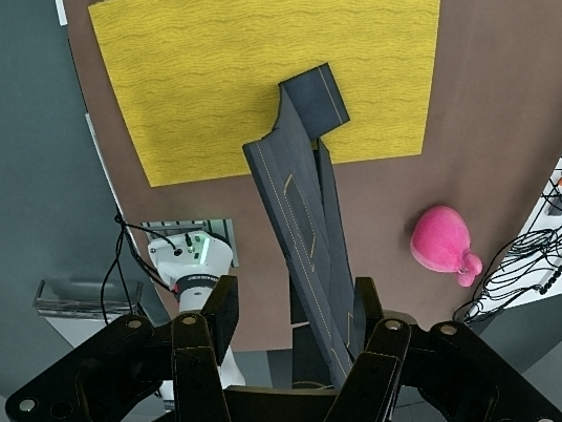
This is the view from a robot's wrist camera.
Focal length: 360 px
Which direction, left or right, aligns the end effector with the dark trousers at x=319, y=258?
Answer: right
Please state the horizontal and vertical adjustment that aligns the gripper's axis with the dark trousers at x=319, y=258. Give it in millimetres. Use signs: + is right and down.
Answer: [13, 45]
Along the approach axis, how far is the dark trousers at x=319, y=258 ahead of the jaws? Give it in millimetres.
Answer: 160
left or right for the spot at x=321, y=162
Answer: right
